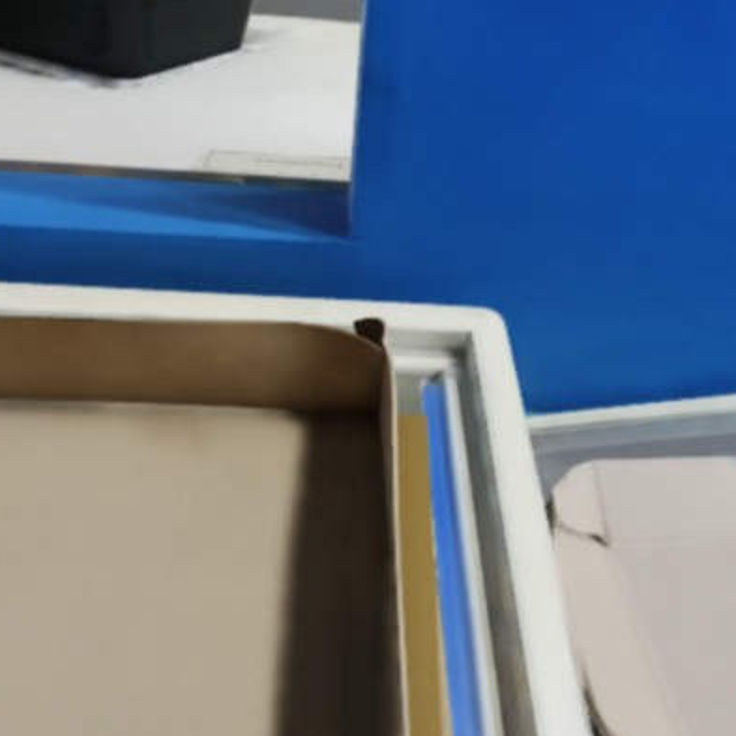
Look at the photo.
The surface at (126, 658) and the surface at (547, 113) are 42.3 cm apart.
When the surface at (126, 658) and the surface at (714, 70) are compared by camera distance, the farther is the surface at (714, 70).
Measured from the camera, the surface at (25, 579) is 27.4 cm away.
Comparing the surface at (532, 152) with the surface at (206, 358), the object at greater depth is the surface at (532, 152).
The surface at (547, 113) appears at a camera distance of 53.1 cm.
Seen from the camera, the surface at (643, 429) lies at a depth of 64.5 cm.
